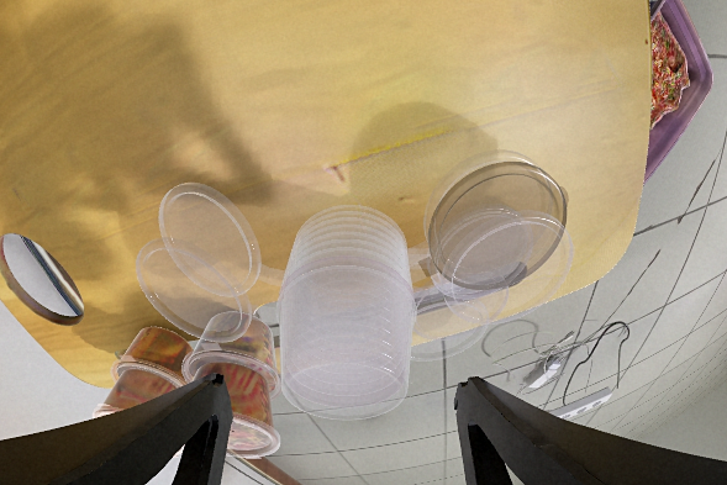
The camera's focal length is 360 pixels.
In the pointing direction, the distance still to close between the jaws and the empty cup at (328, 375) is 0.7 centimetres.
In the pointing direction, the distance still to close between the jaws and point (277, 188) is 7.0 centimetres.
In the pointing direction, the distance still to close between the jaws and point (72, 25) is 4.0 centimetres.
To bring the tool in line with point (277, 188), nudge it left.
